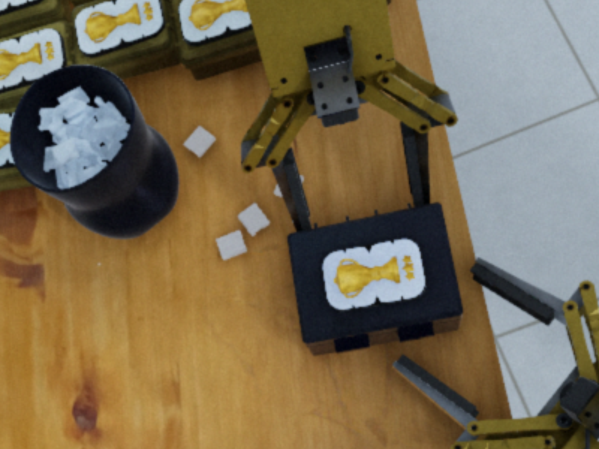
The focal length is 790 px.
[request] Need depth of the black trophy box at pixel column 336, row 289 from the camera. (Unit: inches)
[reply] 23.4 in
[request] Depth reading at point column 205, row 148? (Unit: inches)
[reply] 28.0 in
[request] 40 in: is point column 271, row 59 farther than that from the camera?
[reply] no
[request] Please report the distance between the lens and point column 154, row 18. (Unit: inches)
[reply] 28.0 in
